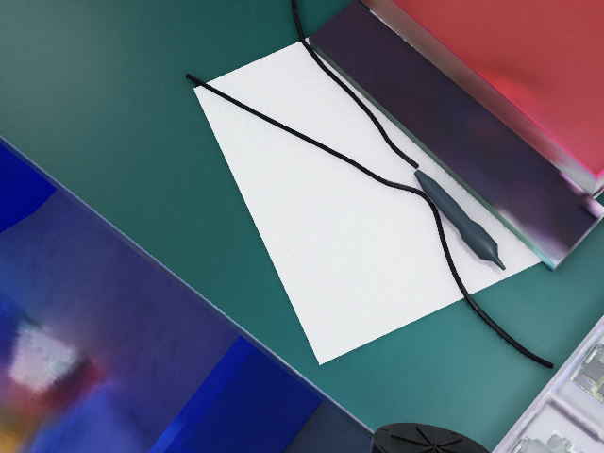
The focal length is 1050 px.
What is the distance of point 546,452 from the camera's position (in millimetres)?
726

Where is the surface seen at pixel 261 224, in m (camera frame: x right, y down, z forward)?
(-0.035, -0.002, 0.913)

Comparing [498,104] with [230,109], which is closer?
[498,104]

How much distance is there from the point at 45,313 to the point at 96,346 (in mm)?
109

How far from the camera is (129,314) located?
133.6cm

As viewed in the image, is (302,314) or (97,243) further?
(97,243)

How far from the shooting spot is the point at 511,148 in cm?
89.6

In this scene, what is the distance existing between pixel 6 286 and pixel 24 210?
0.440ft

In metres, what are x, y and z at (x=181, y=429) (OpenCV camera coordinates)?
(-0.131, 0.221, 1.137)

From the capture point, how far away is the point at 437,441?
0.55m

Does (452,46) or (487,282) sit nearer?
(487,282)

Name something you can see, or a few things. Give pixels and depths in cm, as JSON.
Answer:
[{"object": "white paper", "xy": [294, 194], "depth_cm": 92.1}, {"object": "white tray", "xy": [571, 411], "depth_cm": 73.0}, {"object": "dark rectangular strip", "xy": [531, 179], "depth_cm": 88.2}]

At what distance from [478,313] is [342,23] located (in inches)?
12.04

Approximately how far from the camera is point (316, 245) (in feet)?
2.95

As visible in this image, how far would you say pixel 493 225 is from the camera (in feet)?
2.90

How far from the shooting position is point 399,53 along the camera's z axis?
950 mm

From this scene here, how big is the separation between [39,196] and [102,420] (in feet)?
1.19

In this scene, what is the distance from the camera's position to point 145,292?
135.7 centimetres
